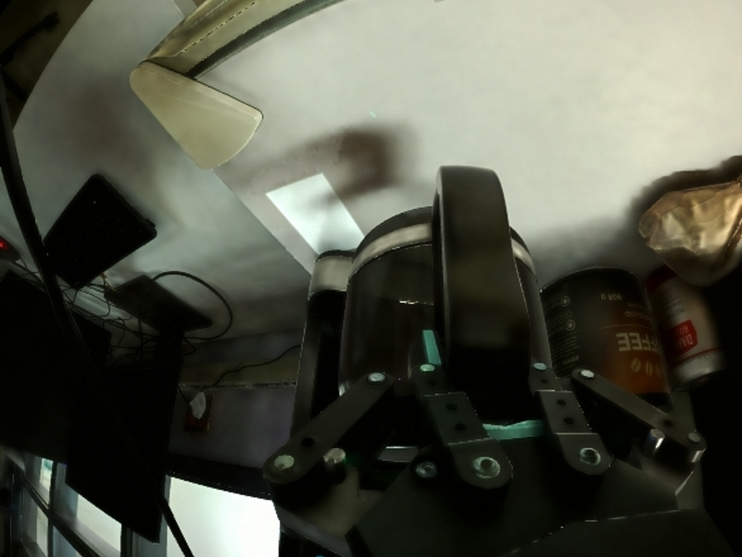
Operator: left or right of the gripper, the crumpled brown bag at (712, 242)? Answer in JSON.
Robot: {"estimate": "right"}
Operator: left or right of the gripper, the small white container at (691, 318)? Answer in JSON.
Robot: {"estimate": "right"}
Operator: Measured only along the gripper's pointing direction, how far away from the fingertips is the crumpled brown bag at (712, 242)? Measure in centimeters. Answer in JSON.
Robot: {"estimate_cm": 7.3}
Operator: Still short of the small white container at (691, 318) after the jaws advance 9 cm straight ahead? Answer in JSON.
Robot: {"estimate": true}
